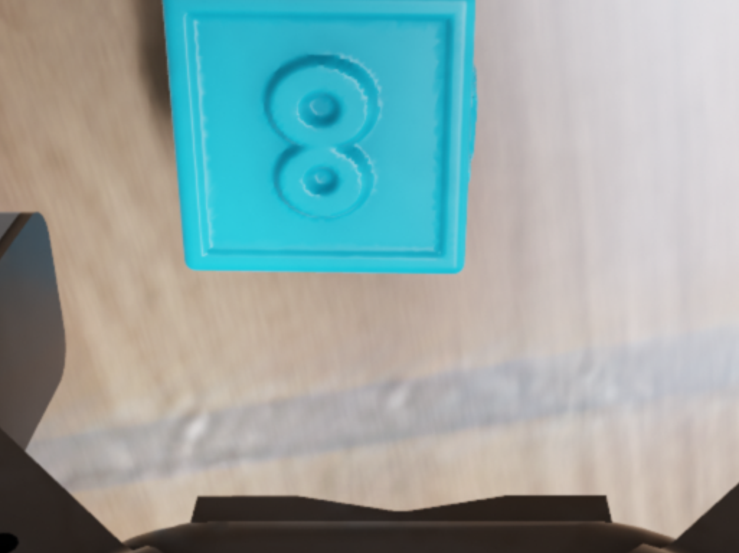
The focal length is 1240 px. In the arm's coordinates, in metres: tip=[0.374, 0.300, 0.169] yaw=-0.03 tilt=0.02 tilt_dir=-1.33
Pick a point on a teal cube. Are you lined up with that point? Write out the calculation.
Teal cube: at (313, 110)
Going straight down, the gripper lands at: (408, 81)
Gap right in the image ~ -0.017 m
Gap up in the image ~ -0.005 m
Image right, in the arm's axes = (cos(yaw), sin(yaw)) = (cos(-0.03), sin(-0.03)) = (1.000, -0.030)
Image up, in the arm's axes = (-sin(yaw), cos(yaw)) = (0.030, 1.000)
Move = gap right * image right + gap up * image up = -0.017 * (1.000, -0.030) + (-0.005) * (0.030, 1.000) = (-0.017, -0.004) m
Target = tip + move = (0.374, 0.300) + (-0.017, -0.004) = (0.357, 0.296) m
Distance to move = sqrt((-0.017)**2 + (-0.004)**2) = 0.017 m
Lined up (within 0.02 m)? 0.017 < 0.02, so yes
